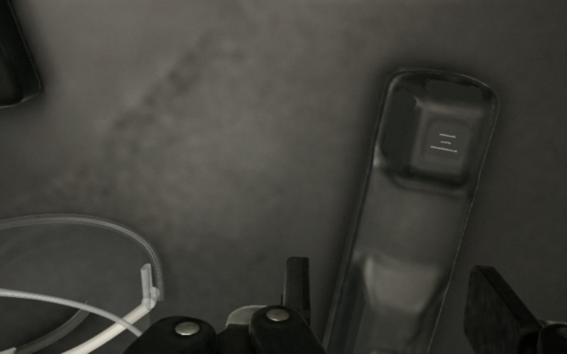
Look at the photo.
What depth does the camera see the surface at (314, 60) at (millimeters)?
236
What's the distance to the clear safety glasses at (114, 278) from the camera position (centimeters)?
23.8
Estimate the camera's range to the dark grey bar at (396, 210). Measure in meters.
0.234
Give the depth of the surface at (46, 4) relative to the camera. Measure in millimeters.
231
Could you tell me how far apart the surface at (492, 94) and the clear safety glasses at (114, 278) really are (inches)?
6.7
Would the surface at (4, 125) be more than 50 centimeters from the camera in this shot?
No
